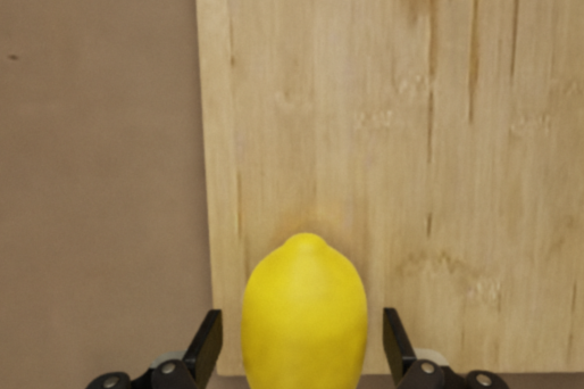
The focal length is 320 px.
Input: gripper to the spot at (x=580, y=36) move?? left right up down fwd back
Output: right 0.152 meters; up 0.153 meters; forward 0.013 meters
